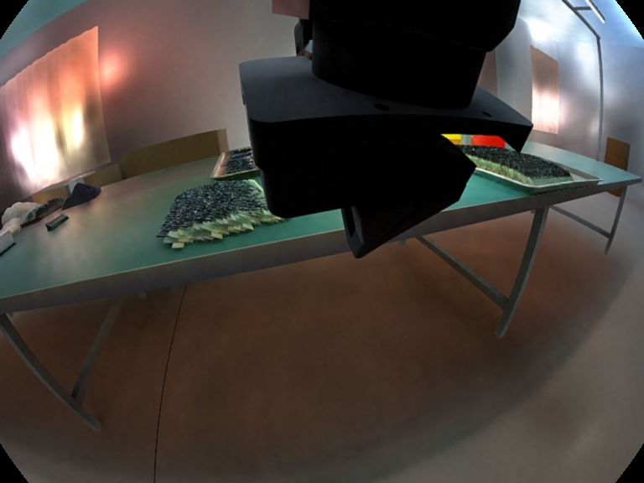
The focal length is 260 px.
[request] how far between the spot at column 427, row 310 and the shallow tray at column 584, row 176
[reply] 0.945 m.
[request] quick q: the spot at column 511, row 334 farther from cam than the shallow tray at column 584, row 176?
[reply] Yes.
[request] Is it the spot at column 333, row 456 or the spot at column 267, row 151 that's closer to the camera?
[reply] The spot at column 267, row 151.
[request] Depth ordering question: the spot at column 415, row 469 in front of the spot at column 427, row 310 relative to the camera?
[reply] Yes.
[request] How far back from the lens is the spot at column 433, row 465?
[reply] 0.543 m.
